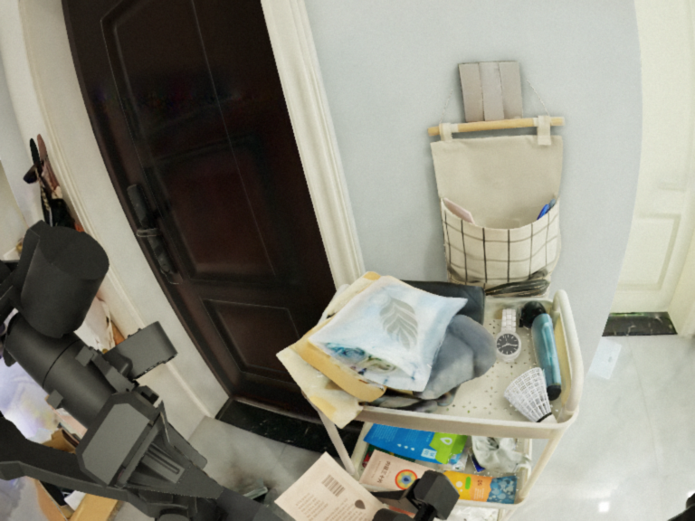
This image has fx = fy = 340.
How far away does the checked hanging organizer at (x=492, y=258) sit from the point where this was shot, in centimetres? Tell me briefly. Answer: Around 46.0 centimeters.
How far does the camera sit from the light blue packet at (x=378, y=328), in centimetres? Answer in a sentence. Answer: It's roughly 40.1 centimeters from the lens.
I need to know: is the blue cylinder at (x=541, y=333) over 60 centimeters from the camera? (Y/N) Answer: N.
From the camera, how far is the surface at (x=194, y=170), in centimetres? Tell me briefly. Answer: About 85.0 centimeters.
